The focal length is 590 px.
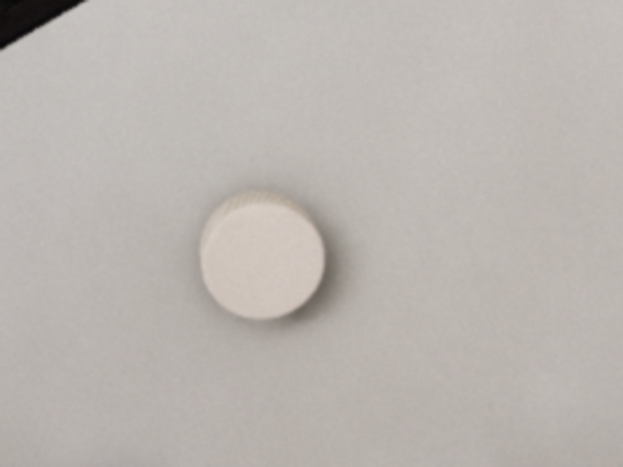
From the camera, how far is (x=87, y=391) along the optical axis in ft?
0.714

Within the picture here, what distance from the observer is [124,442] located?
0.747ft

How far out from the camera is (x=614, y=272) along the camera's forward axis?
24.6 cm

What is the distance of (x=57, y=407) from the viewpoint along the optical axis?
8.56 inches

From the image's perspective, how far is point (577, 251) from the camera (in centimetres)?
24.0

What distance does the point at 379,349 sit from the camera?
0.777ft

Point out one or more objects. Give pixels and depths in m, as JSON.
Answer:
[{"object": "white bottle cap", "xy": [246, 260], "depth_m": 0.197}]

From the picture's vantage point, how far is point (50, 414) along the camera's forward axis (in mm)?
218

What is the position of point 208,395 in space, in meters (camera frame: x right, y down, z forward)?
(-0.042, 0.062, 0.229)

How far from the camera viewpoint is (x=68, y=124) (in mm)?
186

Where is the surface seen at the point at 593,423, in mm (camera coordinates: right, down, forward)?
(116, 79, 269)
